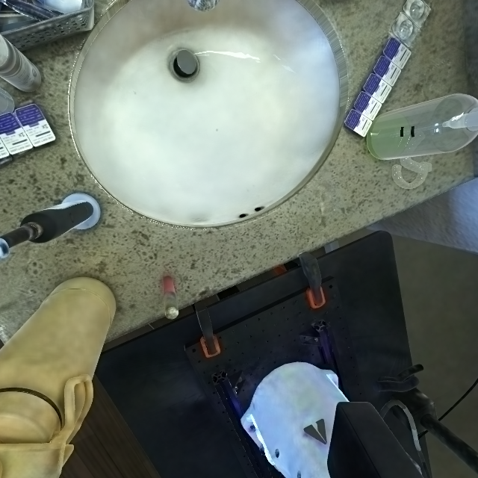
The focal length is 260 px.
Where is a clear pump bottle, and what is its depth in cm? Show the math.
Position in the image: (440, 115)
Edge pixels: (440, 98), (454, 150)
Apparent size = sqrt((454 - 440)**2 + (150 - 98)**2) = 54 px
True size ~ 7.1 cm
Distance from the camera = focal length * true size / apparent size = 260 * 7.1 / 54 = 34.2 cm
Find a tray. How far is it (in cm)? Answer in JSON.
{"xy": [78, 25], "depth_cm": 30.8}
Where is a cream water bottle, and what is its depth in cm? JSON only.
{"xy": [72, 331], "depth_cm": 26.6}
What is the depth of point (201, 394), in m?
0.493
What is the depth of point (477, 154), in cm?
48.8
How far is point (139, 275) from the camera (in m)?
0.412
